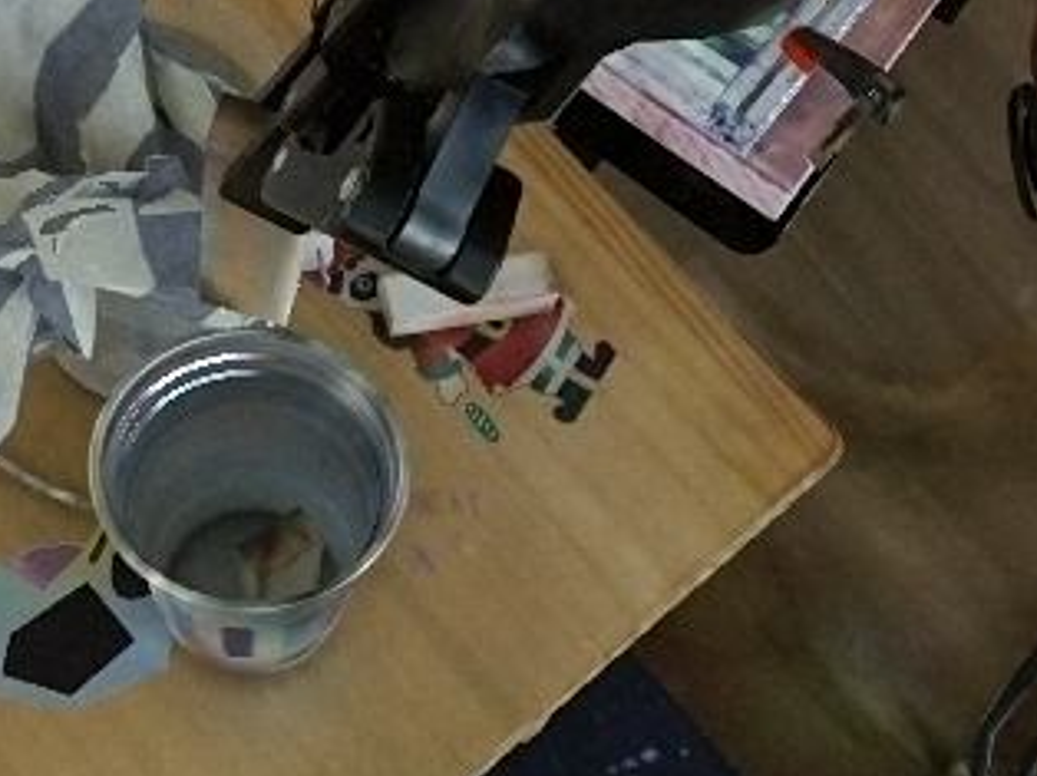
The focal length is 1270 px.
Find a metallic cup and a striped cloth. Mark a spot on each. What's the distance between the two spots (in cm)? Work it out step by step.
Metallic cup: at (153, 467), depth ~ 43.5 cm
Striped cloth: at (54, 94), depth ~ 42.8 cm
Difference across the image ~ 12.9 cm
Depth difference = 43.5 - 42.8 = 0.7 cm
Straight-line distance = sqrt(difference across the image**2 + depth difference**2) = sqrt(12.9**2 + 0.7**2) = 12.9 cm
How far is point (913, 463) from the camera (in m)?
1.724
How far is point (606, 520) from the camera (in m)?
0.545
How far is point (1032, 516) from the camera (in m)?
1.732
